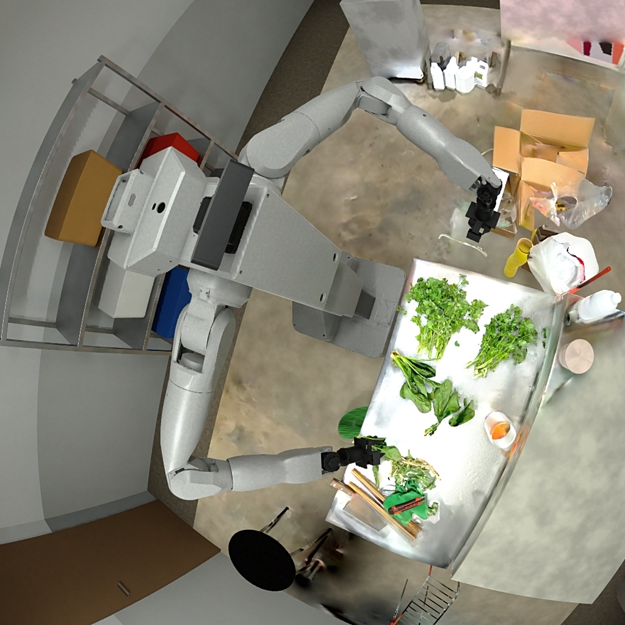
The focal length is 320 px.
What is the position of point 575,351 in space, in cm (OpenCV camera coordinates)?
(81.7, 12.0, 74.0)

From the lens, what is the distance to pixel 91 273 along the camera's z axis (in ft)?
4.56

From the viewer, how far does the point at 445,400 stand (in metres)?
1.06

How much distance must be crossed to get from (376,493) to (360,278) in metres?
1.09

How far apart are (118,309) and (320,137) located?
5.023ft

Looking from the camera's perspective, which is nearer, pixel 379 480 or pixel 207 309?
pixel 207 309

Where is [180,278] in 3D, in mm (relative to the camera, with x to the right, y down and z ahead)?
(-907, -238, 2048)

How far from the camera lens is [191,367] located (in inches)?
26.40

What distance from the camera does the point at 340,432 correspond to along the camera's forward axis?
5.490ft

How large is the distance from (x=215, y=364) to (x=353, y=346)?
1.10m

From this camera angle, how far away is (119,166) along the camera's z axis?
1438 millimetres

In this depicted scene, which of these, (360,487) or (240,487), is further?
(360,487)

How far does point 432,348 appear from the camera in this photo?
1092 millimetres

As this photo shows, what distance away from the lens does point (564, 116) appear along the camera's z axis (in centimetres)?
115.4

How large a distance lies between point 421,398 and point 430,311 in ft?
1.05

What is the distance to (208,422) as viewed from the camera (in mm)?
2343
